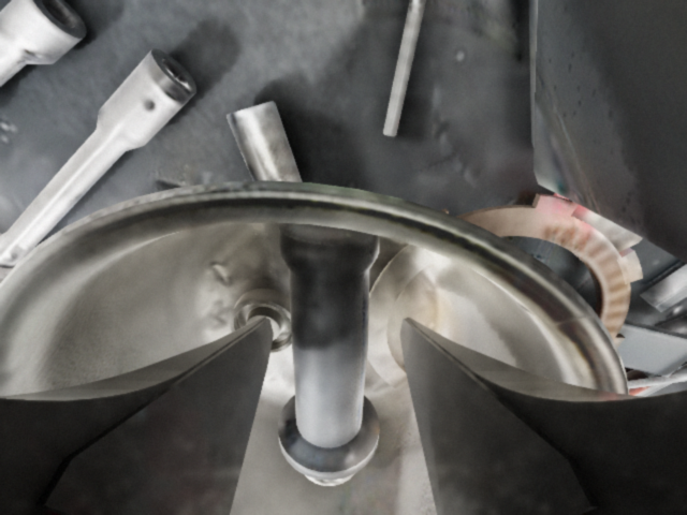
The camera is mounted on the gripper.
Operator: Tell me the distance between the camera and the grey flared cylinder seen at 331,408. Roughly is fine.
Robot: 5 in
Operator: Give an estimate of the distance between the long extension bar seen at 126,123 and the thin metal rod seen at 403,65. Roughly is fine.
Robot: 4 in
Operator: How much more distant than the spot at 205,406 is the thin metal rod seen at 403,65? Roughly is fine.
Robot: 2 in
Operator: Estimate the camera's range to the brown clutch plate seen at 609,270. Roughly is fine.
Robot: 5 in
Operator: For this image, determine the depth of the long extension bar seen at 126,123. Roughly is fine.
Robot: 5 in
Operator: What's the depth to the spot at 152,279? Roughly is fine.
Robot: 5 in
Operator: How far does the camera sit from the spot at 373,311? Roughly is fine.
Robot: 6 in
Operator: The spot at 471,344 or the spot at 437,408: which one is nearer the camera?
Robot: The spot at 437,408
